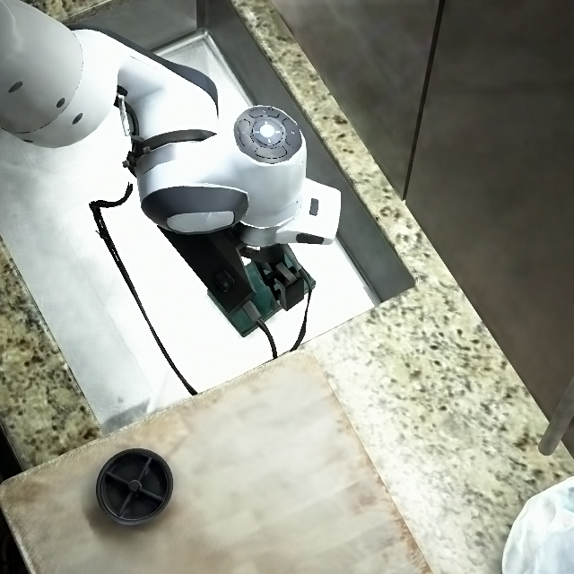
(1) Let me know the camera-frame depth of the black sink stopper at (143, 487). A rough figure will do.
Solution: 1.6 meters
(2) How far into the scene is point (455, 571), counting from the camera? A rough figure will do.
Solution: 1.6 meters
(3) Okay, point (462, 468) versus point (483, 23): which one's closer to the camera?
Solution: point (483, 23)
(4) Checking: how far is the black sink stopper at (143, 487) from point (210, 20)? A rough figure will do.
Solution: 0.7 meters
